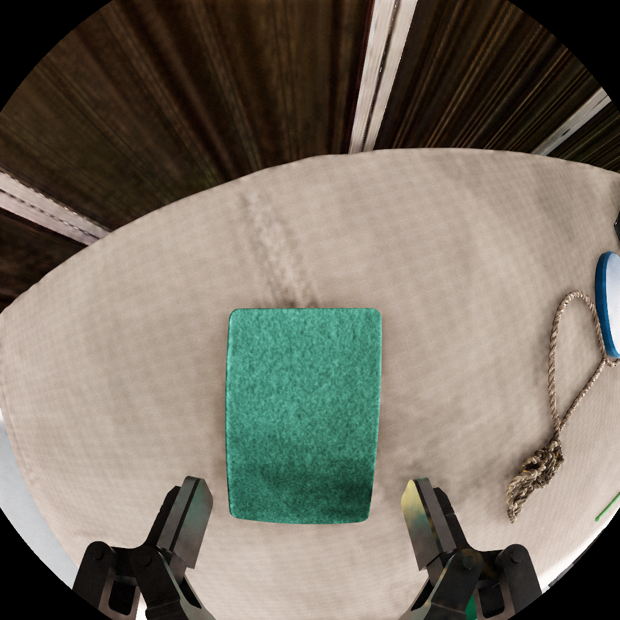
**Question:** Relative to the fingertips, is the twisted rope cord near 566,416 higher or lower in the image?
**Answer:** higher

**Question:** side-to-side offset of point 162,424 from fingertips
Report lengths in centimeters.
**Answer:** left by 8.0

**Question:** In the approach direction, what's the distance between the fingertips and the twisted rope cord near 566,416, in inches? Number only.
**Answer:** 0.6

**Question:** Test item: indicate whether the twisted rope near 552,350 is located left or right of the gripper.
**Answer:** right

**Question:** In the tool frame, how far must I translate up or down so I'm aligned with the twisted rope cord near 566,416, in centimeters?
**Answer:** down by 1.0

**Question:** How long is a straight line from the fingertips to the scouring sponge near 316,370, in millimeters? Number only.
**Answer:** 54

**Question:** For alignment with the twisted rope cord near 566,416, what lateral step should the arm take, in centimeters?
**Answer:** right by 19.7

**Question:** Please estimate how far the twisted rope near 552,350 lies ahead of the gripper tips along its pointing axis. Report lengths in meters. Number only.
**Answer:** 0.035

